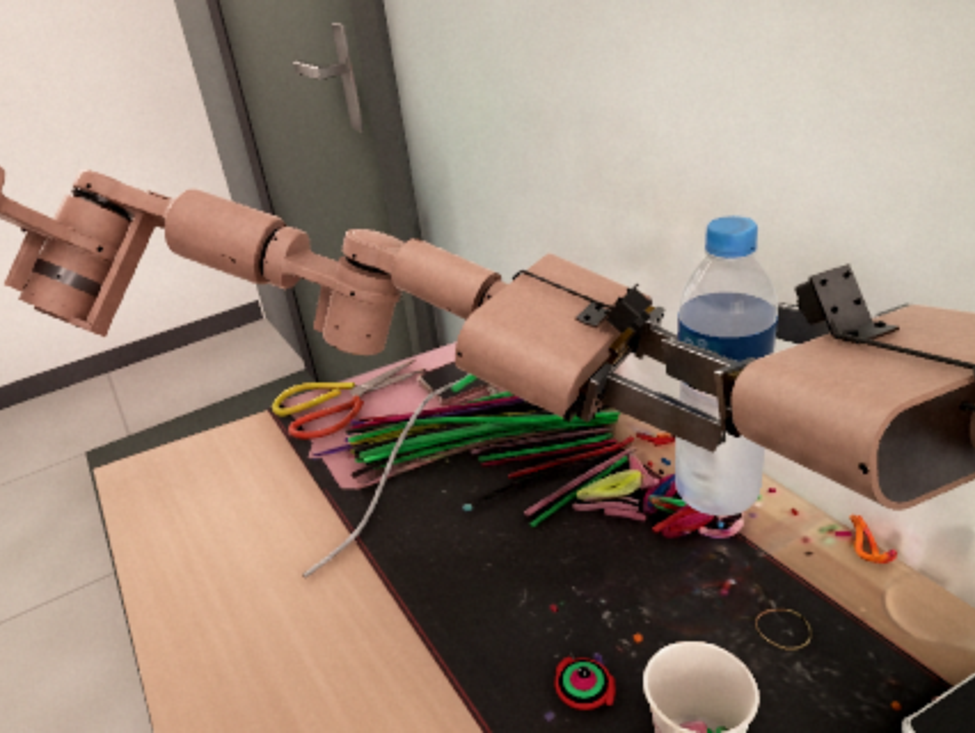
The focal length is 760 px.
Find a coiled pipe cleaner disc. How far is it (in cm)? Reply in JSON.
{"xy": [587, 686], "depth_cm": 56.3}
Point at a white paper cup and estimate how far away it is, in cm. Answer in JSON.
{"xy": [715, 683], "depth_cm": 51.8}
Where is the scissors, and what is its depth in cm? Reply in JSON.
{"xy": [369, 385], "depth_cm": 97.1}
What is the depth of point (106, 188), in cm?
71.4
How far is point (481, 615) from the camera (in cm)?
64.5
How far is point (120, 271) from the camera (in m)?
0.719
